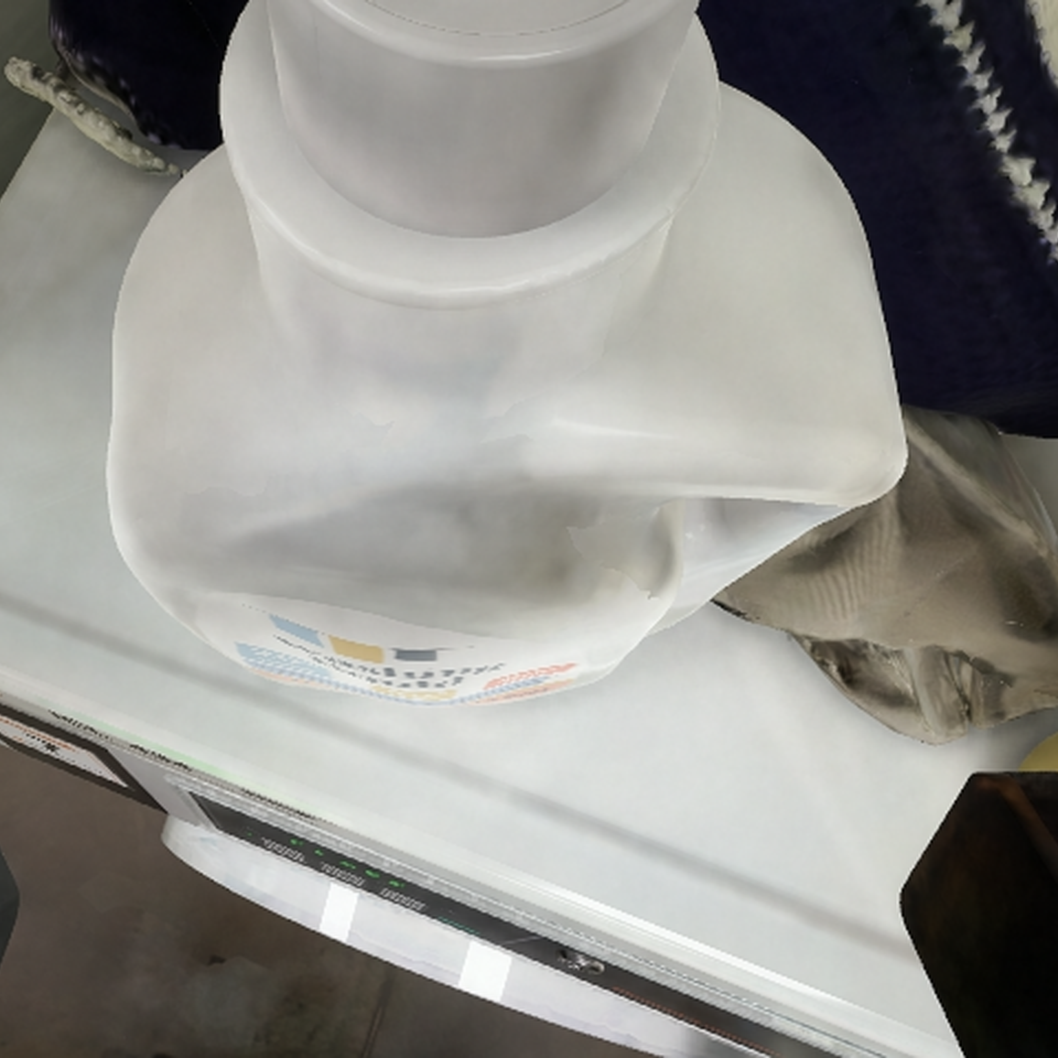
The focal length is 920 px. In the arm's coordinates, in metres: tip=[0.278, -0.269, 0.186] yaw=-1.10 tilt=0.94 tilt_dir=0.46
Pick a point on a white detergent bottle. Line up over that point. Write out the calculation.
White detergent bottle: pixel (605, 435)
Spot straight below the gripper: (408, 773)
Error right in the image ≈ 0.025 m
Error up in the image ≈ 0.042 m
Image right, in the arm's axes = (cos(yaw), sin(yaw)) = (cos(-1.10), sin(-1.10)) = (0.454, -0.891)
Image up, in the arm's axes = (-sin(yaw), cos(yaw)) = (0.891, 0.454)
Move = error right · image right + error up · image up = 0.025 · (0.454, -0.891) + 0.042 · (0.891, 0.454) = (0.049, -0.003) m
Goal = tip + move = (0.278, -0.269) + (0.049, -0.003) = (0.327, -0.272) m
Length of the move = √(0.049² + (-0.003)²) = 0.049 m
Lined up before the move (within 0.02 m)? 0.049 ≥ 0.02, so no
